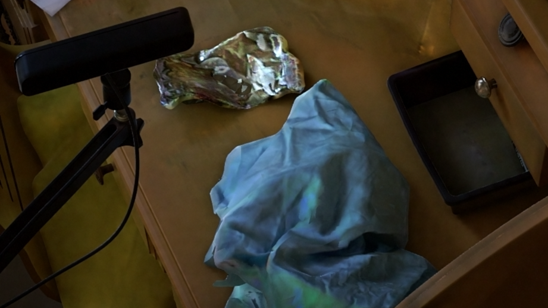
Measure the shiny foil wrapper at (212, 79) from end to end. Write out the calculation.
Actual span ≈ 15.3 cm
Opposite edges: (160, 95), (293, 55)
Span in pixels = √((293 - 160)² + (95 - 55)²) = 139 px
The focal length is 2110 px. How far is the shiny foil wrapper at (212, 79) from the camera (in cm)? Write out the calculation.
Distance = focal length · actual span / span in pixels = 2110 · 15.3 / 139 = 232.3 cm
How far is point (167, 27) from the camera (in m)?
1.944
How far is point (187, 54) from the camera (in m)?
2.338
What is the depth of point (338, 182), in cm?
213.9
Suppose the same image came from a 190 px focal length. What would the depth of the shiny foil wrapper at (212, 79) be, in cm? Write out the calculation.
Distance = focal length · actual span / span in pixels = 190 · 15.3 / 139 = 20.9 cm
